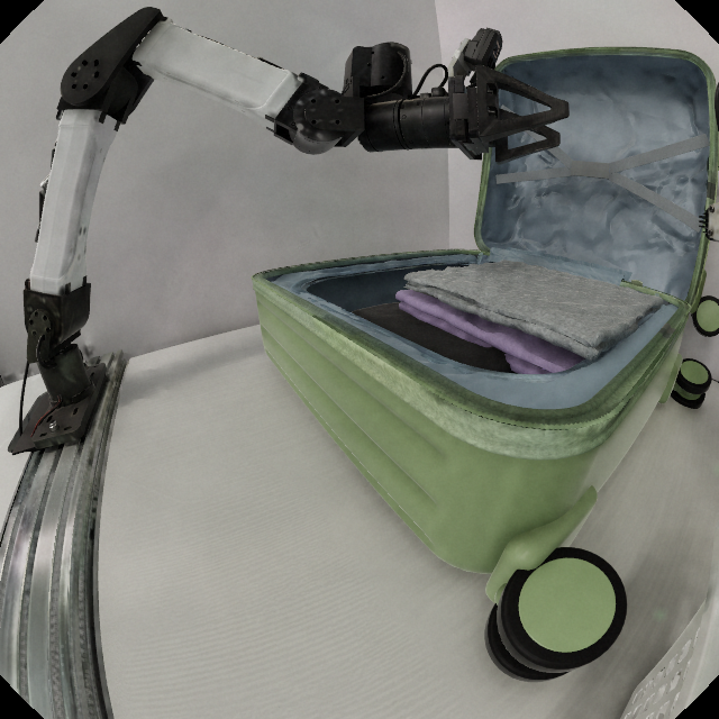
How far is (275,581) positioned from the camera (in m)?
0.158

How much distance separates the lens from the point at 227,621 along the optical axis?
130 mm

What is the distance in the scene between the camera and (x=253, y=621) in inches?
5.21

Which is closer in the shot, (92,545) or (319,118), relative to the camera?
(92,545)

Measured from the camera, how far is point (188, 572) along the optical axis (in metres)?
0.157

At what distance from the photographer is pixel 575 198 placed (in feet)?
1.500

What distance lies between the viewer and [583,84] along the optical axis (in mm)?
349

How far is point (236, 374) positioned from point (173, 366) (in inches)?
4.82

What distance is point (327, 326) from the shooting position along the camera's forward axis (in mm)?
195

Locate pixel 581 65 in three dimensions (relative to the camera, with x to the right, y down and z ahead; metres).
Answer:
(0.380, -0.503, 0.307)

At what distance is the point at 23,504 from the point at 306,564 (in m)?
0.277

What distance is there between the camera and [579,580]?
91mm

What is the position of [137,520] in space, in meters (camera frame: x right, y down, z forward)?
(-0.167, 0.122, 0.188)

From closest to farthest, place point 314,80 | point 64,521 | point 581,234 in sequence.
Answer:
point 64,521 < point 314,80 < point 581,234

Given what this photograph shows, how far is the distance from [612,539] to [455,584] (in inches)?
4.60

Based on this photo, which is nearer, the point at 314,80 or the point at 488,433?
the point at 488,433

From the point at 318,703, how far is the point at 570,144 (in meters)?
0.769
